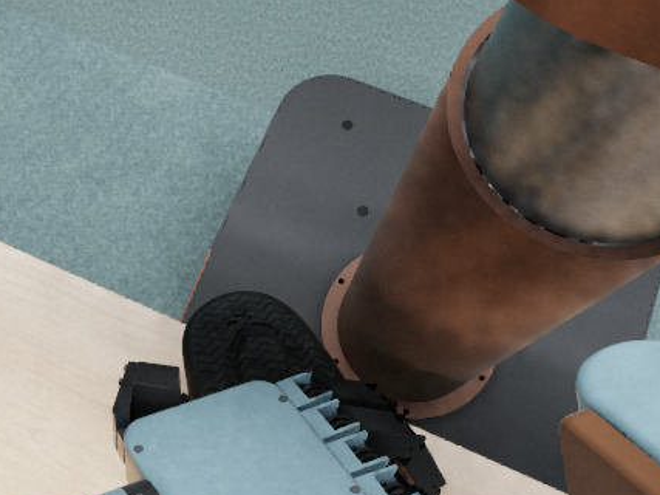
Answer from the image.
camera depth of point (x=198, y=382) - 0.601 meters
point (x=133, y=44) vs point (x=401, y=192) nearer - point (x=401, y=192)
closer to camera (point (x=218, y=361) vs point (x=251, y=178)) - point (x=218, y=361)
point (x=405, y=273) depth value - 0.694 meters
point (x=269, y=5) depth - 1.482 meters
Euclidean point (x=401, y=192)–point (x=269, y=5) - 0.899 meters
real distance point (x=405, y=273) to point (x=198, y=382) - 0.177 meters
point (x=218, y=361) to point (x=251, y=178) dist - 0.526 meters
